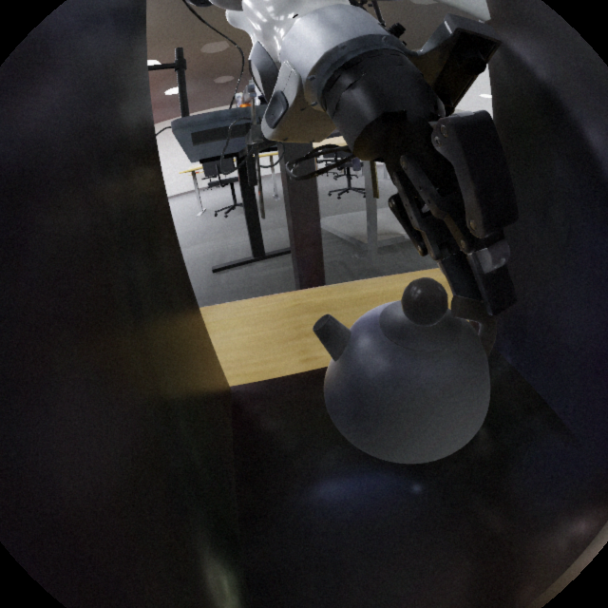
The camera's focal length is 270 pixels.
Along the camera's viewing axis, the kettle at pixel (378, 408) is 14.0 cm out.
Along the camera's viewing axis, the spot at (472, 113) is 7.8 cm out.
Along the camera's viewing axis, the spot at (376, 104) is 11.5 cm out.
Along the camera's viewing axis, the spot at (297, 178) is 25.1 cm out.
